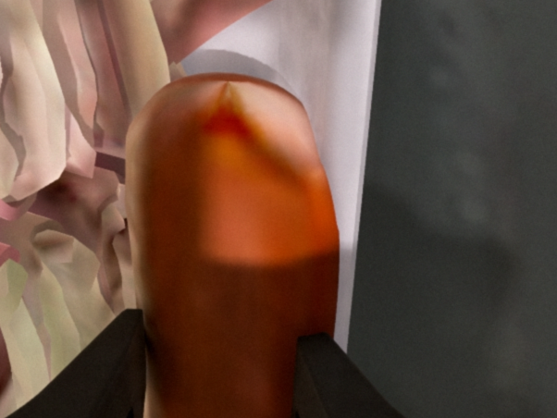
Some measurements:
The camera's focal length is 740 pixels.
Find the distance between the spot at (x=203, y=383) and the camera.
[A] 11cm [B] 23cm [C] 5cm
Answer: A
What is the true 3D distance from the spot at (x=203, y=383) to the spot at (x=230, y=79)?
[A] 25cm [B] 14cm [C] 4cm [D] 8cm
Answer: C
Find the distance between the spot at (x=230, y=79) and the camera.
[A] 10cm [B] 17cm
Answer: A
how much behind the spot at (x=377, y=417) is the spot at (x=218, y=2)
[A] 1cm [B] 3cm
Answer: B
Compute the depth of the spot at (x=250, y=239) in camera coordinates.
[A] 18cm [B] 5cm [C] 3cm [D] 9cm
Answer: D
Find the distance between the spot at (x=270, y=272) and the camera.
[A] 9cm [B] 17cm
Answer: A
